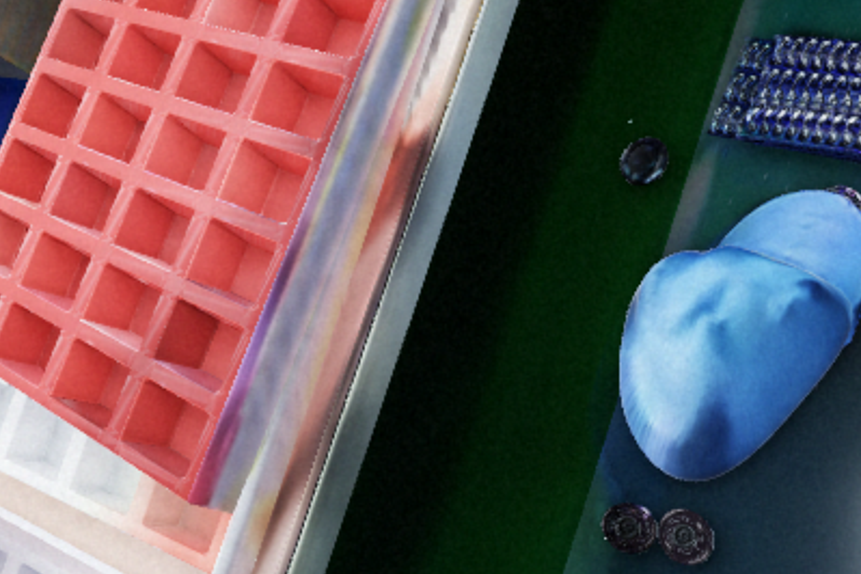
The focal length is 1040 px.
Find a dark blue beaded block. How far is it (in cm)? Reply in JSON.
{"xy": [840, 87], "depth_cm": 97.7}
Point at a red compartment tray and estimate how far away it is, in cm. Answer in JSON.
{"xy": [119, 307], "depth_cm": 71.8}
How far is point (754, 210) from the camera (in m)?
1.02
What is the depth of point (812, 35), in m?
1.04
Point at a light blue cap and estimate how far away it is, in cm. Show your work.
Location: (801, 296)
Edges: (632, 431), (856, 207)
Apparent span = √((856 − 632)² + (431 − 207)²) = 317 px
Physical span ≈ 28.7 cm
Depth = focal length × physical span / apparent span = 1040 × 28.7 / 317 = 94.2 cm
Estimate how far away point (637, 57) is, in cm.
113.3
